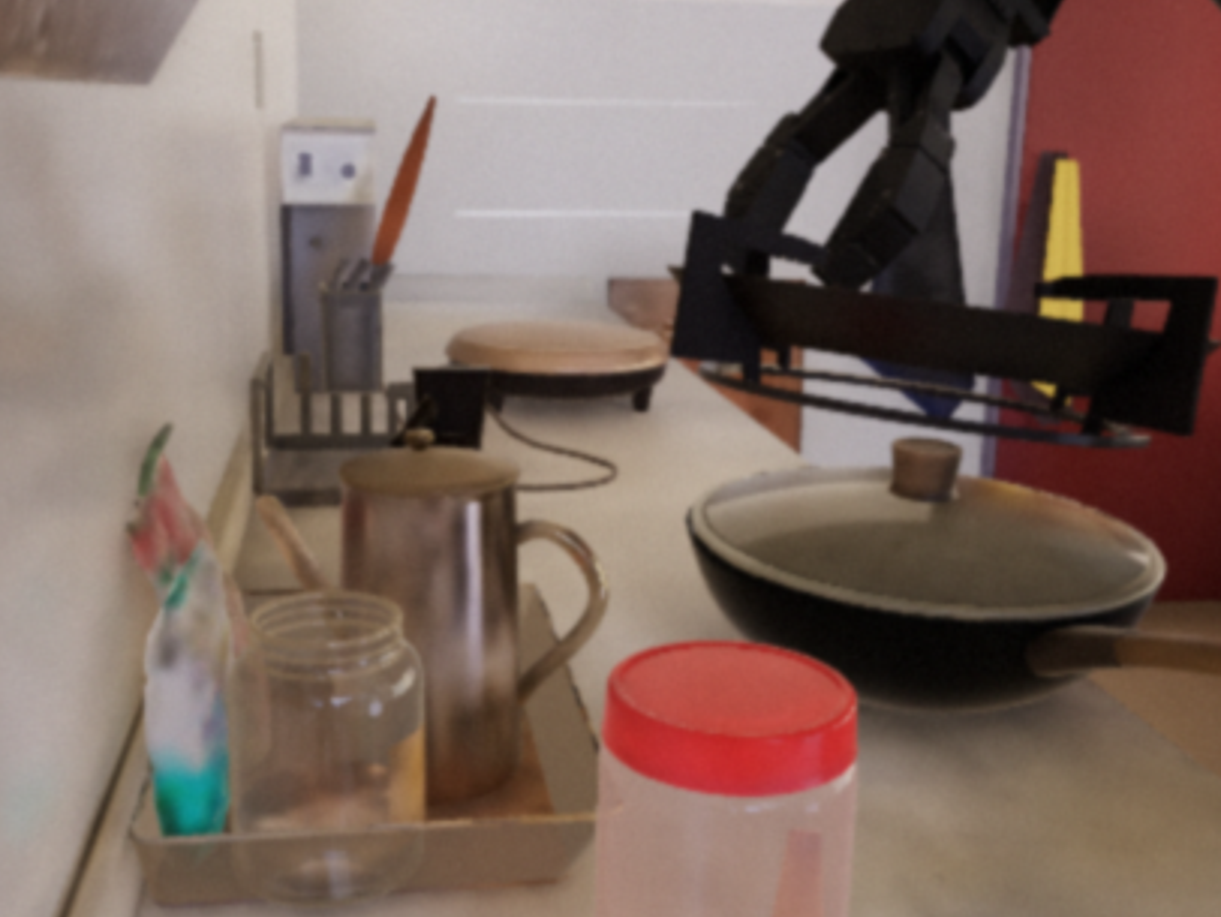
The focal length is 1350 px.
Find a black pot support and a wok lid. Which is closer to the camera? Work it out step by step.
Black pot support: at (1150, 386), depth ~ 51.2 cm
Wok lid: at (1048, 560), depth ~ 86.9 cm
Compare the depths: 51.2 < 86.9
Answer: black pot support
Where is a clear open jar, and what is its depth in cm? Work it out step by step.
Position in the image: (335, 686)
Edges: (326, 589), (326, 826)
Size in the image = 826 - 589 = 237 px
Actual size ~ 12.5 cm
Depth = focal length * actual size / size in the image = 1350 * 12.5 / 237 = 71.2 cm
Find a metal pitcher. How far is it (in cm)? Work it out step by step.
Position in the image: (416, 542)
Edges: (472, 496), (477, 799)
Size in the image = sqrt((477 - 472)**2 + (799 - 496)**2) = 303 px
Actual size ~ 17.8 cm
Depth = focal length * actual size / size in the image = 1350 * 17.8 / 303 = 79.3 cm
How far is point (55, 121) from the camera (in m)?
0.589
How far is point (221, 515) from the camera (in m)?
1.154
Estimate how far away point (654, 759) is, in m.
0.479
